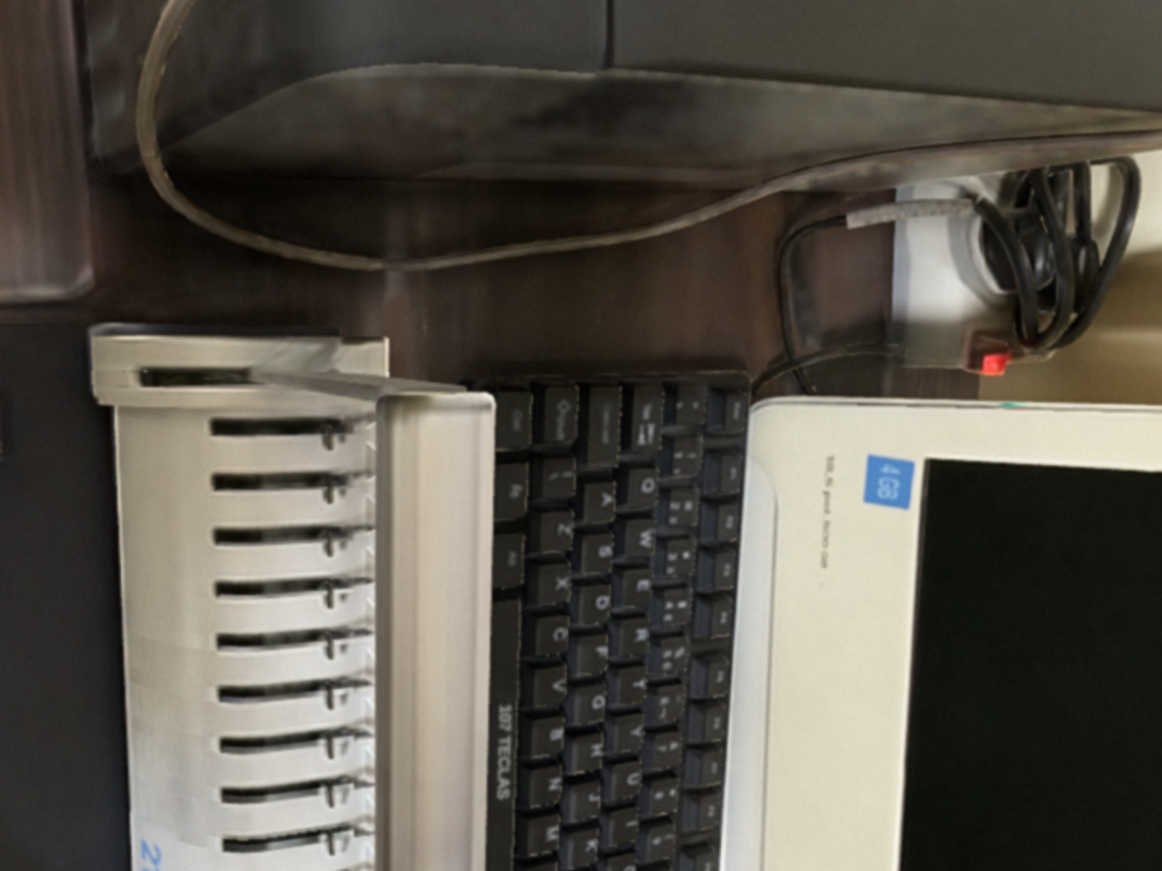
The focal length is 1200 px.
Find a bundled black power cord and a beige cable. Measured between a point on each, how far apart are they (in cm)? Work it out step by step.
Bundled black power cord: pixel (1035, 238), depth ≈ 46.9 cm
Beige cable: pixel (147, 137), depth ≈ 27.2 cm
Difference across the image ≈ 30.3 cm
Depth difference = 46.9 - 27.2 = 19.7 cm
Straight-line distance = √(difference across the image² + depth difference²) = √(30.3² + 19.7²) = 36.1 cm
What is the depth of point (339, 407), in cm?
31.3
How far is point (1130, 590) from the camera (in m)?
0.389
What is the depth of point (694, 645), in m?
0.474
